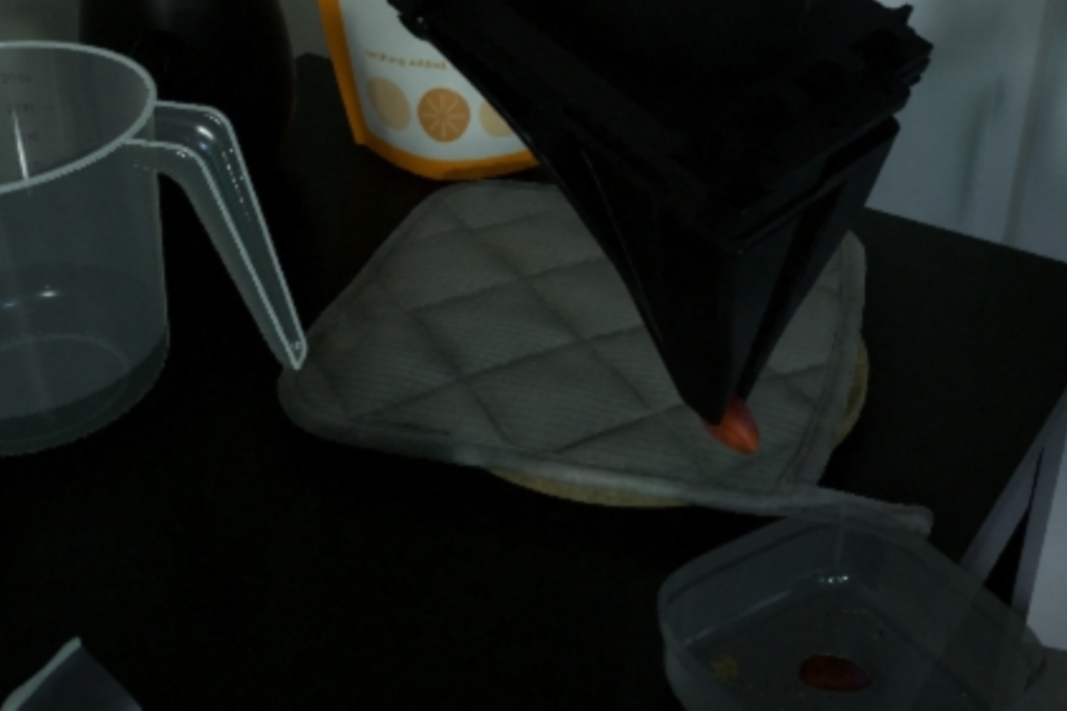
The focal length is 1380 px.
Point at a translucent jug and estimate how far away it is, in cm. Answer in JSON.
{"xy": [1, 201], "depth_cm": 43.8}
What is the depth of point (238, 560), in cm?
46.0
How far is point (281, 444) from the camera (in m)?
0.515
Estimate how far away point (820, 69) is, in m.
0.290
